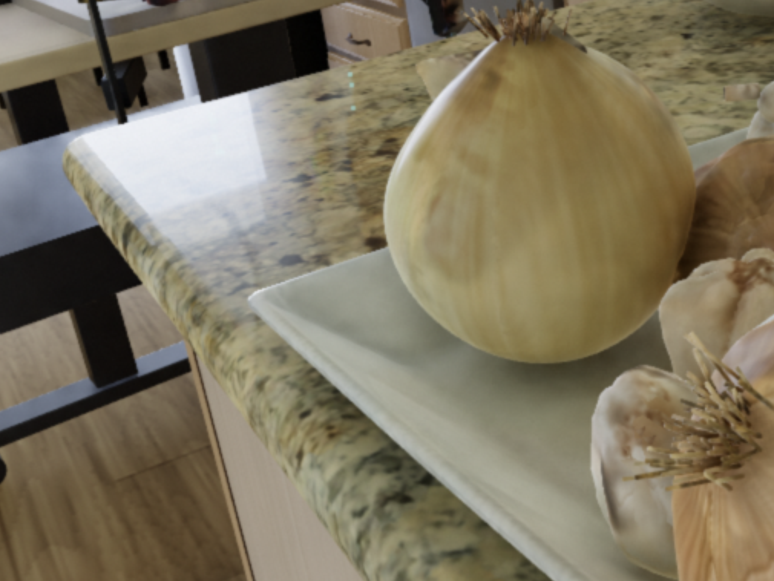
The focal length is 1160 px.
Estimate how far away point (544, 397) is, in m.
0.340
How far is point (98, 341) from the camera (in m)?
2.077
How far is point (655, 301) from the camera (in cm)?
33.3
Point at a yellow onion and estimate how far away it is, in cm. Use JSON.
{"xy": [489, 200], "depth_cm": 30.9}
